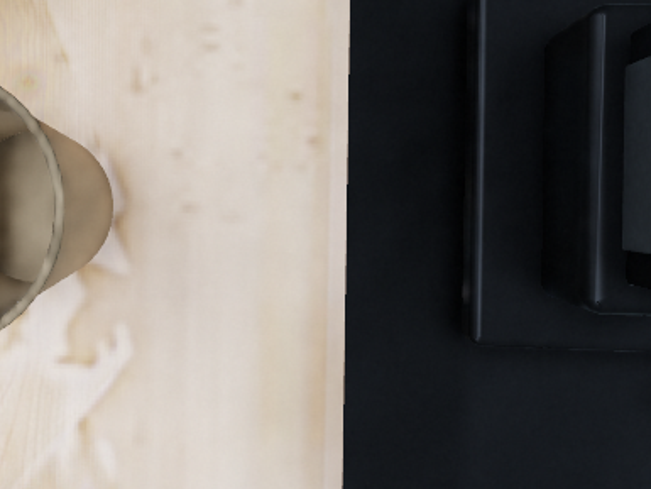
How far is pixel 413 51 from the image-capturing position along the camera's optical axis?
0.548m

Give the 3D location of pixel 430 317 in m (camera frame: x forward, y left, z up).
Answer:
(0.559, -0.074, -0.052)

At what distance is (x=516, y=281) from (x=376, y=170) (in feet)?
0.403

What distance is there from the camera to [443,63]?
0.549 metres

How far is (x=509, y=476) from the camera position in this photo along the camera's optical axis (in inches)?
22.33

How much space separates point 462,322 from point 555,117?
0.157 metres

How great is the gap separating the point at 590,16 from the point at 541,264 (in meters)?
0.166

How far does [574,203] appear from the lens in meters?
0.469

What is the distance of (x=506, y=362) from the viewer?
563mm

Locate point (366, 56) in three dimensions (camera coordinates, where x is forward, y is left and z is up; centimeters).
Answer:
(54.7, -2.9, 13.9)

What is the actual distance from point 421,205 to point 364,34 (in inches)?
5.21

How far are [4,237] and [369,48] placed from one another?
0.364m

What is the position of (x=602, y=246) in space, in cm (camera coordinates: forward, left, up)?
(45.0, -15.4, 0.0)

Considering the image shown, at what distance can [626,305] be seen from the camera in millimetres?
453

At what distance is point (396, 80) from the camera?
1.801 ft

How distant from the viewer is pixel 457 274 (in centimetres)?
55.8

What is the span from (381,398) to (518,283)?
12.8 centimetres

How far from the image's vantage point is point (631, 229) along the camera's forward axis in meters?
0.437
